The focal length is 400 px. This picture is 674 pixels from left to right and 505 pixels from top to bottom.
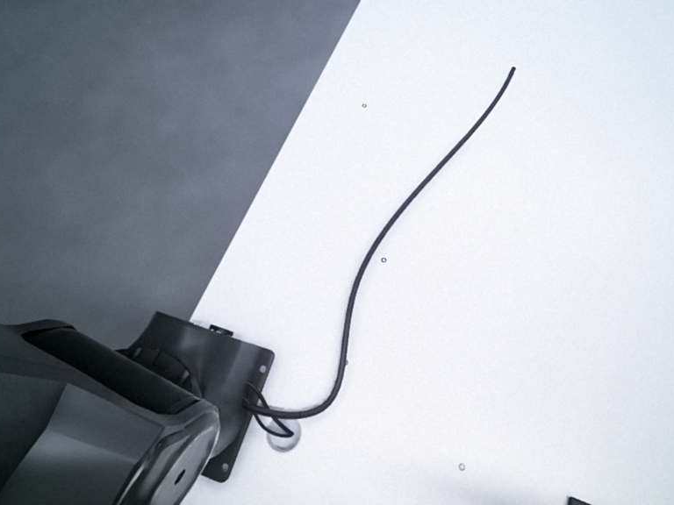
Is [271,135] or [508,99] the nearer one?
[508,99]

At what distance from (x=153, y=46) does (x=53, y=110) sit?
1.275ft

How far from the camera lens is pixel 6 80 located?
4.633 ft

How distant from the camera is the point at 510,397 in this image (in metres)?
0.301

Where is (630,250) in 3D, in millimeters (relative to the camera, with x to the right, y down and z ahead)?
(259, -2, 341)

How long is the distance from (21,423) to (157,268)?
112.7cm

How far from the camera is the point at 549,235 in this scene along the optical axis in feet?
1.142

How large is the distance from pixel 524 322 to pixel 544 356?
0.098 ft

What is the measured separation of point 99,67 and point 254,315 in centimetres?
147.4

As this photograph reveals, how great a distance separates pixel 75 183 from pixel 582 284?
1.398 m

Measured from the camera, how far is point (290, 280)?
1.120 ft

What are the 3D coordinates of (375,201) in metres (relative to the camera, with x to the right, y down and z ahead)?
(0.036, -0.047, 0.366)

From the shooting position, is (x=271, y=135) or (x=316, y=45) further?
(x=316, y=45)

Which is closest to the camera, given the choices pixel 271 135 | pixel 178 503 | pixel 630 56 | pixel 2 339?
pixel 2 339

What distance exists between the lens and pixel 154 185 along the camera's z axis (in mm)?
1247

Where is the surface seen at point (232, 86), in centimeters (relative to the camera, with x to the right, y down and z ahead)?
(-34.6, -55.2, 134.5)

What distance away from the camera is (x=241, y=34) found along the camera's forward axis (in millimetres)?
1412

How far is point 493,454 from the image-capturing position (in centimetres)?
28.8

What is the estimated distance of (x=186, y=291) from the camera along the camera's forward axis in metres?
1.135

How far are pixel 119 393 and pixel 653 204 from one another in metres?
0.436

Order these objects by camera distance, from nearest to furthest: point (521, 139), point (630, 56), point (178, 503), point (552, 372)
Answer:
1. point (178, 503)
2. point (552, 372)
3. point (521, 139)
4. point (630, 56)

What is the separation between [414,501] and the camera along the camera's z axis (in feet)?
0.918
